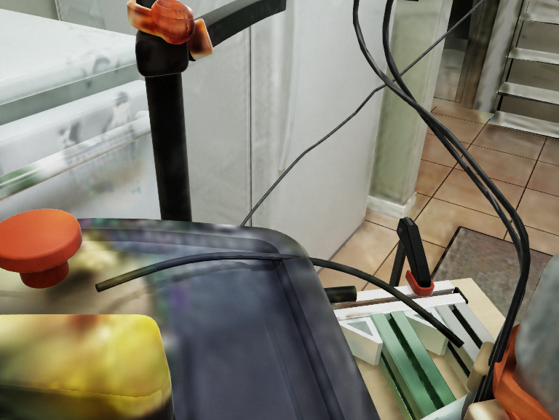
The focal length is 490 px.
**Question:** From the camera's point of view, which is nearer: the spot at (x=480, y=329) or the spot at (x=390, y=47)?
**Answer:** The spot at (x=480, y=329).

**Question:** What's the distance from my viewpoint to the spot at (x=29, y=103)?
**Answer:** 65.3 centimeters.

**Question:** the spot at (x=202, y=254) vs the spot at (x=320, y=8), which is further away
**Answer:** The spot at (x=320, y=8).

